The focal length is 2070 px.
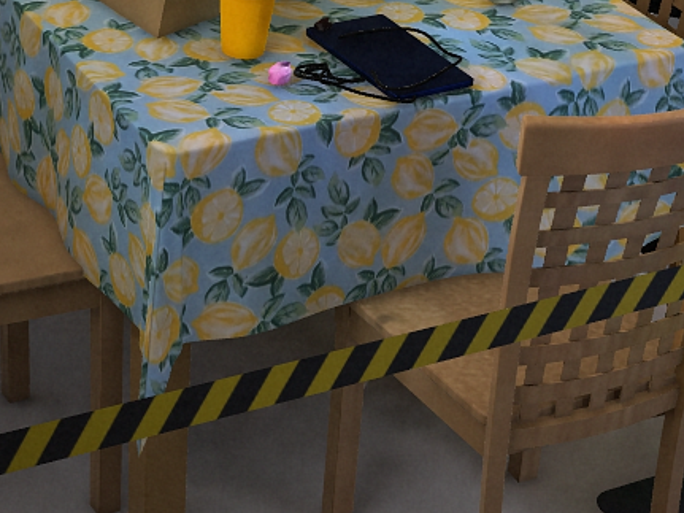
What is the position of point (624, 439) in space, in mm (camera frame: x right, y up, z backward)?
(481, -311, -3523)

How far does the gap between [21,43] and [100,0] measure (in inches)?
5.23

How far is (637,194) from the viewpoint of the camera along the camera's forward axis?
259.0cm

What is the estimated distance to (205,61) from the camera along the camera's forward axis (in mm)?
2946

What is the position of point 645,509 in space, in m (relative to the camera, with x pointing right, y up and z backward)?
(0.491, -0.409, -3.351)

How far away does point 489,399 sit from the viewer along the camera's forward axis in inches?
108.22

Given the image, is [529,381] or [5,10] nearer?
[529,381]

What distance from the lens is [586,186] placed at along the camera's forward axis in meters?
3.064

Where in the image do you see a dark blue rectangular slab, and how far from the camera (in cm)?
[383,50], 299.1 cm

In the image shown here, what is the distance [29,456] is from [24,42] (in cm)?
143.4

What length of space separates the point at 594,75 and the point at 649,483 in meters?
0.761

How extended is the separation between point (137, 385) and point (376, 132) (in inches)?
21.15

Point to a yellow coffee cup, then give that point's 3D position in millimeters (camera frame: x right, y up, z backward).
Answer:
(235, 21), at (-150, 330, -2921)

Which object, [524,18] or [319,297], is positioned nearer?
[319,297]

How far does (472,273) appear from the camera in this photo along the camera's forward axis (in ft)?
10.106

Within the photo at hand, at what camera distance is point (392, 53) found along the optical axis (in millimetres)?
2984

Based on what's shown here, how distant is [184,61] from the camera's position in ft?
9.648

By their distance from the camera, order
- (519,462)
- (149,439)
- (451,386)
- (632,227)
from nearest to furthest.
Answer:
(632,227) < (451,386) < (149,439) < (519,462)

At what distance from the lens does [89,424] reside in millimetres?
1745
